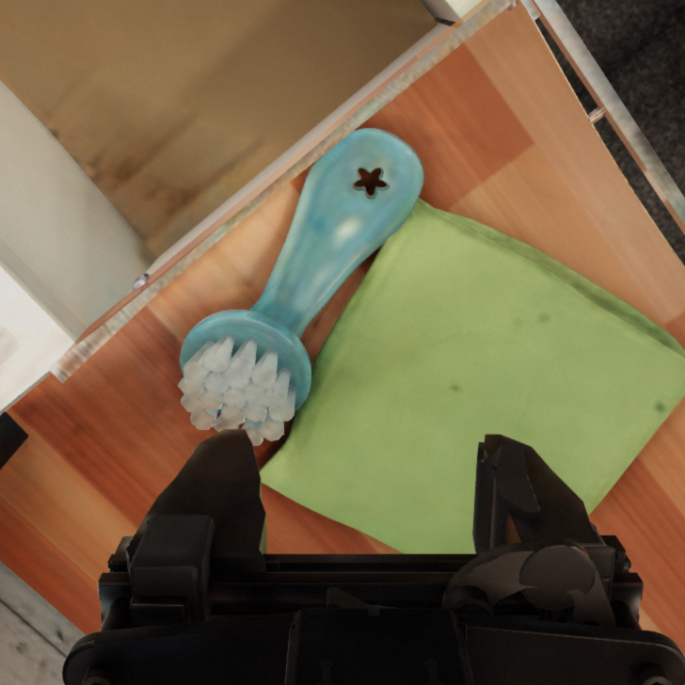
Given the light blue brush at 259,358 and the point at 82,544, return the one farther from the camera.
point at 82,544
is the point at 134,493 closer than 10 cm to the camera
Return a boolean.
False
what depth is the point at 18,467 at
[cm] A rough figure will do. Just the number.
27
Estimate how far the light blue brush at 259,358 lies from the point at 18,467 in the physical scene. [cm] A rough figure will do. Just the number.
10
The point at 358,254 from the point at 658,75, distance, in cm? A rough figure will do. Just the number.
59
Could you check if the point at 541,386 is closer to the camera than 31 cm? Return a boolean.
True
